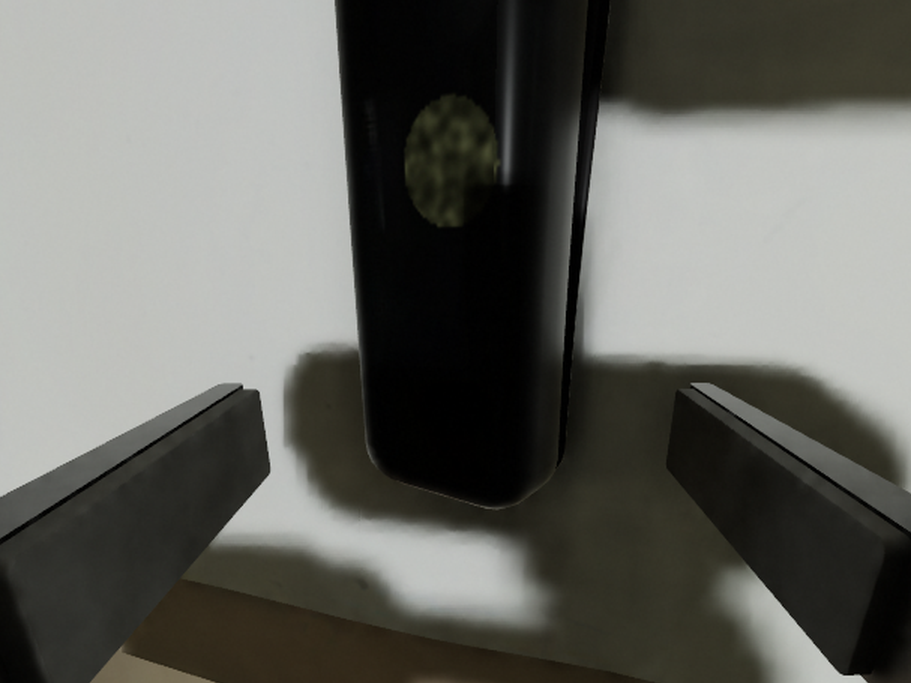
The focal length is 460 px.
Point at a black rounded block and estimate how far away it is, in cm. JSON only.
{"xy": [458, 170], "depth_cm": 8.7}
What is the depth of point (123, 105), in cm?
15.5
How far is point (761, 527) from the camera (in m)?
0.06
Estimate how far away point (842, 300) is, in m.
0.11
